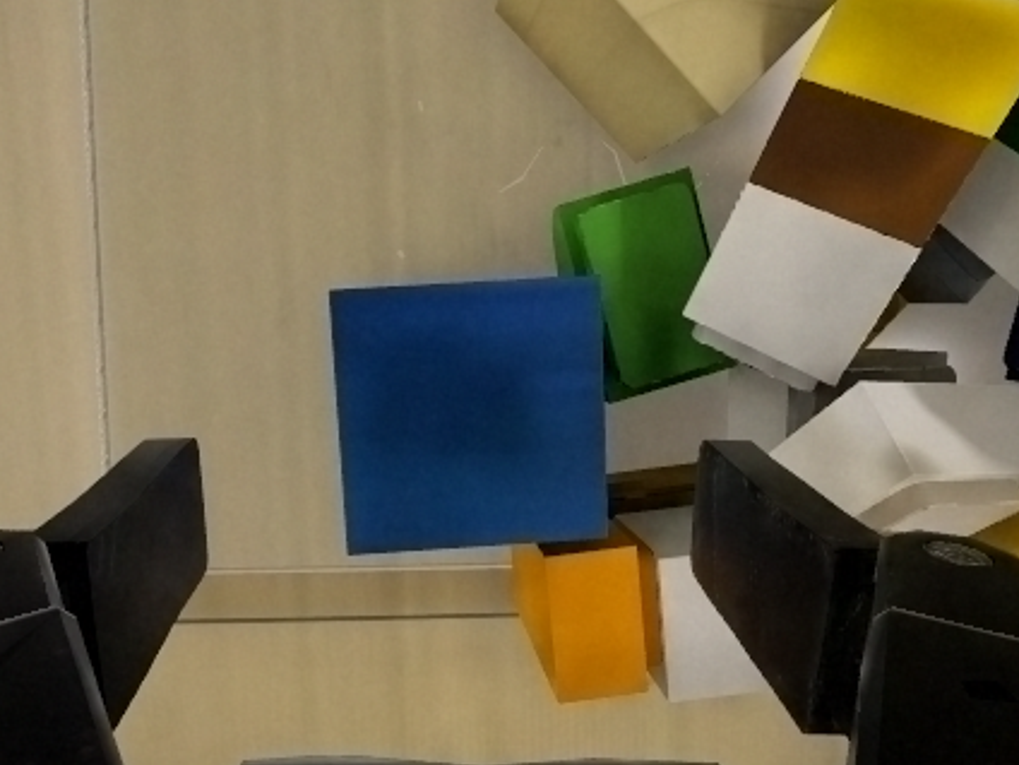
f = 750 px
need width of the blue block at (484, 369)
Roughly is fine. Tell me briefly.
The width of the blue block at (484, 369) is 5 centimeters.
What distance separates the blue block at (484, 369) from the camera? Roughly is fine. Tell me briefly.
Looking through the camera, the blue block at (484, 369) is about 14 centimeters away.
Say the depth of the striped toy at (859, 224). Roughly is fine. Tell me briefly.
The distance from the camera to the striped toy at (859, 224) is 13 centimeters.
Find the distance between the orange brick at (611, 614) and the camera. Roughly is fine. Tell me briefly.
The orange brick at (611, 614) lies at roughly 15 centimeters from the camera.
